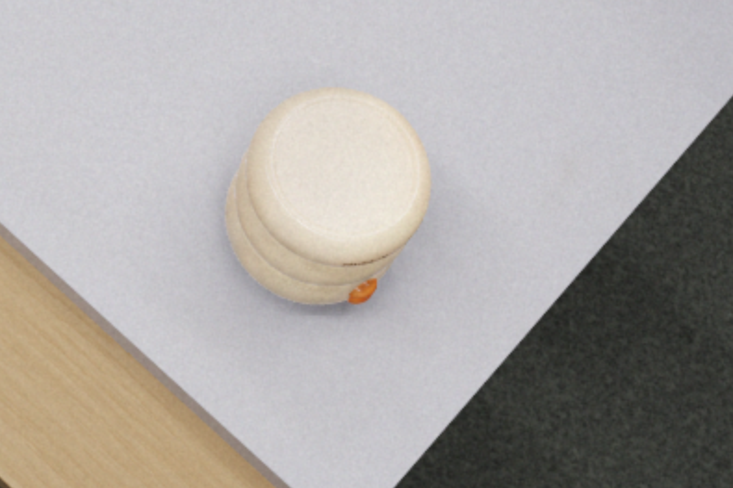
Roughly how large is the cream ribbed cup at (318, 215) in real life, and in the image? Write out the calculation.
True size ≈ 12.7 cm
Endpoints: (278, 296), (377, 98)
Size in the image = √((377 − 278)² + (296 − 98)²) = 221 px
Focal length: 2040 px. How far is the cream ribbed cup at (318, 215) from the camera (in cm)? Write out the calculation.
Depth = focal length × true size / size in the image = 2040 × 12.7 / 221 = 117.2 cm
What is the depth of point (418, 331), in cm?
118.5
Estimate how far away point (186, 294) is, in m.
1.169
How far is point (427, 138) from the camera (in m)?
1.236
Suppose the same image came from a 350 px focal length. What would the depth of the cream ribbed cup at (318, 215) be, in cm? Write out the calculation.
Depth = focal length × true size / size in the image = 350 × 12.7 / 221 = 20.1 cm
